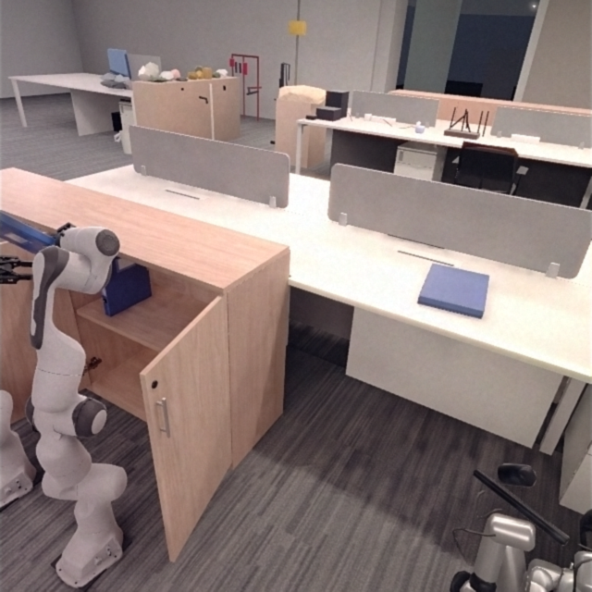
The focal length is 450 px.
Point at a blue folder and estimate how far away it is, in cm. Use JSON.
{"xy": [444, 294], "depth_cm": 170.7}
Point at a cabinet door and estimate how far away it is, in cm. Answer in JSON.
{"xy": [191, 471], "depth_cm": 151.3}
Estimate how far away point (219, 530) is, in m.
1.684
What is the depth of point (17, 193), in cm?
213.4
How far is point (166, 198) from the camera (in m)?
2.600
